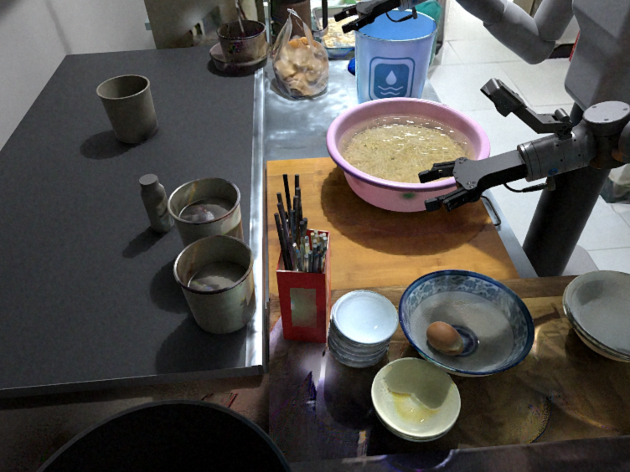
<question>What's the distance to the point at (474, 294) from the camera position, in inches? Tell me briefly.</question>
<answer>Estimated at 31.9 in.</answer>
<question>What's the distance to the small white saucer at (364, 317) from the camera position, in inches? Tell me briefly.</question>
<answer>Estimated at 28.9 in.</answer>
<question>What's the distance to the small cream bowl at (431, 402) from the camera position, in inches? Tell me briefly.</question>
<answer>Estimated at 27.2 in.</answer>
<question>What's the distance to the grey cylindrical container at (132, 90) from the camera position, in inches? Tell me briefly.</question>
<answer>Estimated at 49.5 in.</answer>
